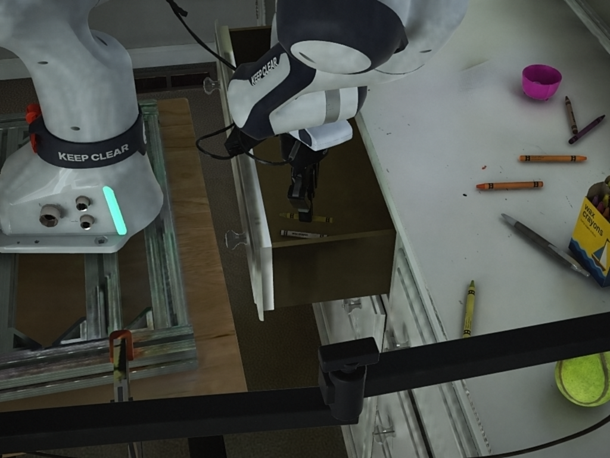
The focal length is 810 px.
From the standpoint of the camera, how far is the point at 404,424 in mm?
1165

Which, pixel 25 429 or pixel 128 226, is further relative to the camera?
pixel 128 226

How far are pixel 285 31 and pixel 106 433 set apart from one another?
13.32 inches

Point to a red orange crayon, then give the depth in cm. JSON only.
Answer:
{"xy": [486, 186], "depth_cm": 107.1}

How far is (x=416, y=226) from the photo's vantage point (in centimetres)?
102.4

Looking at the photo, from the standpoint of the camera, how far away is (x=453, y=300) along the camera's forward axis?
932 millimetres

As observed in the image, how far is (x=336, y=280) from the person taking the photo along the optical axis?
1.222 m

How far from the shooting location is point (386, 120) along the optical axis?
1190 mm

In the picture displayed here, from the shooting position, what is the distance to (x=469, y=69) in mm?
1293

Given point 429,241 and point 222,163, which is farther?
point 222,163

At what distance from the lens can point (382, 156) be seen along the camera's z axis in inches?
44.39

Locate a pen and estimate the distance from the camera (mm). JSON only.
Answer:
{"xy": [522, 228], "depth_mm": 1008}

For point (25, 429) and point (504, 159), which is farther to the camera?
point (504, 159)

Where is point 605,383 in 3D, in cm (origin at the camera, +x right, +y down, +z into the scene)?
(29.4, 15.1, 78.8)

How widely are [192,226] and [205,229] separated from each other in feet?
0.065

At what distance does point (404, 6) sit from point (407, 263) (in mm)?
501

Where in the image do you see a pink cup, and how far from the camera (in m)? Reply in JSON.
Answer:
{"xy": [531, 74], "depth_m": 1.246}

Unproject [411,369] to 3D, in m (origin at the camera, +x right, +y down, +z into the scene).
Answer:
(0.068, 0.090, 0.516)

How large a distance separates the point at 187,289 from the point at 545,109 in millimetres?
603

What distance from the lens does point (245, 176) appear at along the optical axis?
124.9cm
